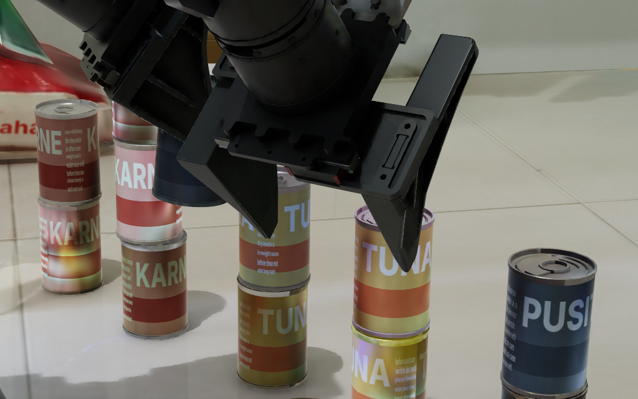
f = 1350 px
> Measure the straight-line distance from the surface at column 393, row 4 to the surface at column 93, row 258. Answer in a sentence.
The direct distance between the surface at column 393, row 4 and the surface at column 93, row 258 works out to 56.0 centimeters.
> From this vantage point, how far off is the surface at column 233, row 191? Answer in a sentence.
The camera is separated from the surface at column 233, row 191 by 72.1 centimeters.
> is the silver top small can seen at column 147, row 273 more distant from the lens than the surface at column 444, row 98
Yes.
